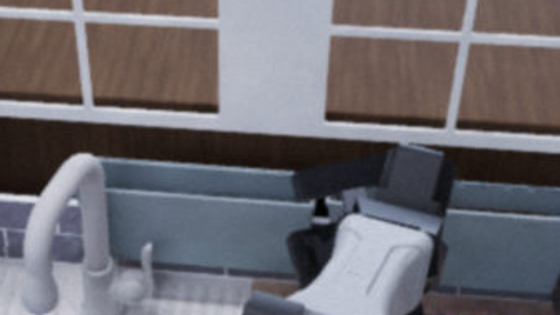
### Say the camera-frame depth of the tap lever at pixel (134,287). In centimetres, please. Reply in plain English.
That's 112.9 cm.

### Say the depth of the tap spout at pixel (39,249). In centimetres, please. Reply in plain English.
That's 94.7 cm.

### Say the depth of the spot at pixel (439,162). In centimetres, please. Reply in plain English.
That's 85.3 cm.

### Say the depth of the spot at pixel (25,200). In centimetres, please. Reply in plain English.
That's 116.2 cm.

